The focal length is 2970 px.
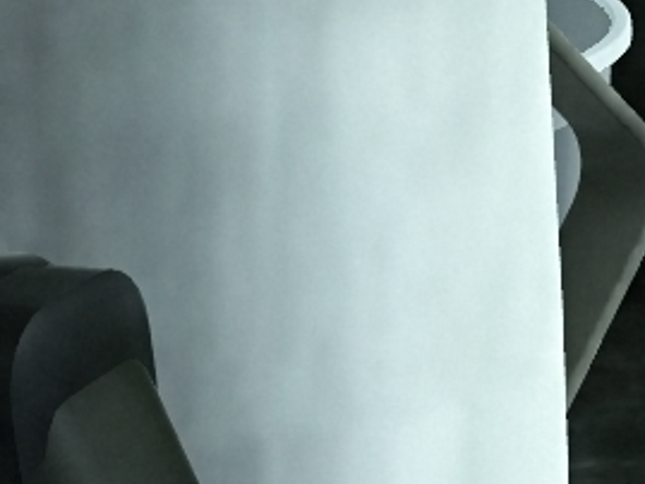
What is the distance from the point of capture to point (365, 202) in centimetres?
40.1

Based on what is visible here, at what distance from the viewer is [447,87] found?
404 mm

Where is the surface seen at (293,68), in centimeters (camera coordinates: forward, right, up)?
(39.3, -0.4, 2.3)

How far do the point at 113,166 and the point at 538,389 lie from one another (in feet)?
0.246

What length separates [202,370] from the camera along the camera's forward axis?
1.326ft

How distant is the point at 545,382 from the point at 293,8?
77mm

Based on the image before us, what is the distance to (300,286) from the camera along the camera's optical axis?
0.401m

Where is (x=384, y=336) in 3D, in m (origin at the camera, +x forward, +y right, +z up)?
(0.407, 0.009, -0.013)

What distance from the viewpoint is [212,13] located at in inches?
15.33

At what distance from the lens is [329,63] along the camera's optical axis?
39.4 cm

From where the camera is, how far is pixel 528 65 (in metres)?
0.420

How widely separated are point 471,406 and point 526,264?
0.022 m

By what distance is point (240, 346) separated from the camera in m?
0.403

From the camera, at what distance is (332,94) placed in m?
0.395

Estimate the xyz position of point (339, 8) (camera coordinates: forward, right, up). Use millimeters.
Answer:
(392, 2, 31)
